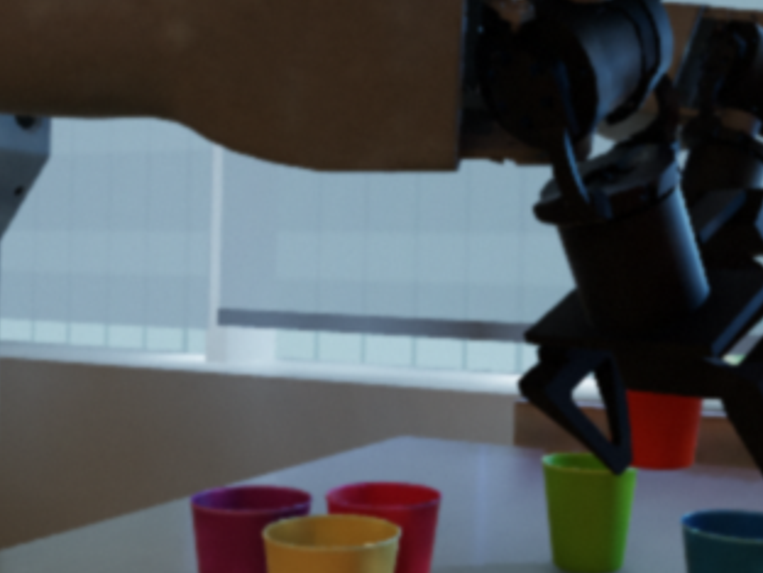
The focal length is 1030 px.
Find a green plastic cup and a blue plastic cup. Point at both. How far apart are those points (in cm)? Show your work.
Green plastic cup: pixel (580, 498), depth ≈ 77.3 cm
Blue plastic cup: pixel (751, 552), depth ≈ 57.3 cm
Offset across the image ≈ 7.4 cm
Depth offset = 77.3 − 57.3 = 20.0 cm
Distance = √(offset across the image² + depth offset²) = √(7.4² + 20.0²) = 21.3 cm
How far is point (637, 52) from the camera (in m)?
0.42
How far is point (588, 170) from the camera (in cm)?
46.9
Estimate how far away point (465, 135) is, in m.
0.45
